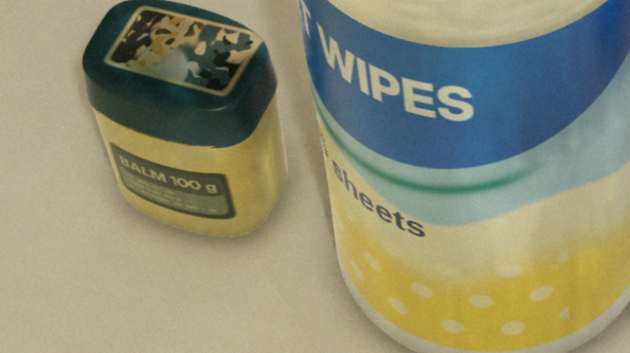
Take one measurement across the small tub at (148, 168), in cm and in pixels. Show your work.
Physical size ≈ 5.9 cm
Edge pixels: (116, 176), (286, 160)
Size in pixels = √((286 − 116)² + (176 − 160)²) = 171 px
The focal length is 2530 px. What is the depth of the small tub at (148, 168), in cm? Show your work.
Distance = focal length × physical size ÷ size in pixels = 2530 × 5.9 ÷ 171 = 87.3 cm
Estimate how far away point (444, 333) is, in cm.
83.0
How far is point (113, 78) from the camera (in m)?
0.83
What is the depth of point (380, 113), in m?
0.74
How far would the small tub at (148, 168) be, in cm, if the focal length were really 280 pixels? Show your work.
Distance = focal length × physical size ÷ size in pixels = 280 × 5.9 ÷ 171 = 9.7 cm
